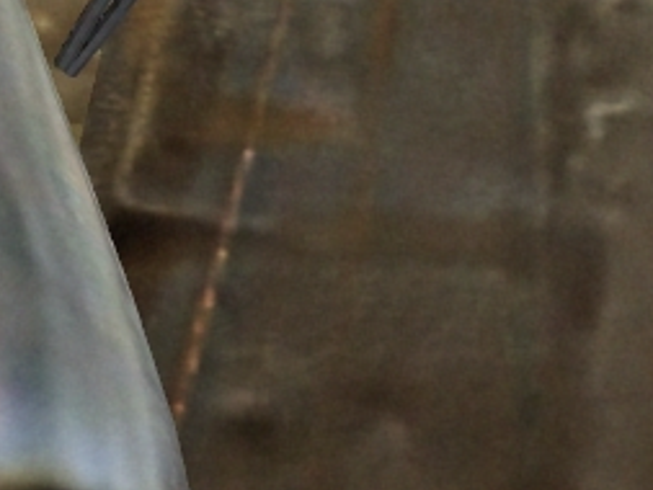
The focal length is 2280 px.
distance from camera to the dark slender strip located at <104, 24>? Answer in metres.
Approximately 0.328 m.

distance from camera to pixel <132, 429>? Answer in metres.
Approximately 0.300 m.

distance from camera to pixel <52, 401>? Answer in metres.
Approximately 0.295 m.

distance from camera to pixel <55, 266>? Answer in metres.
Approximately 0.315 m.

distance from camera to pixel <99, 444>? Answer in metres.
Approximately 0.294 m.

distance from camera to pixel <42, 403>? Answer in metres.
Approximately 0.294 m.

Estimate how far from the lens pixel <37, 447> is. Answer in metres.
Approximately 0.289 m.

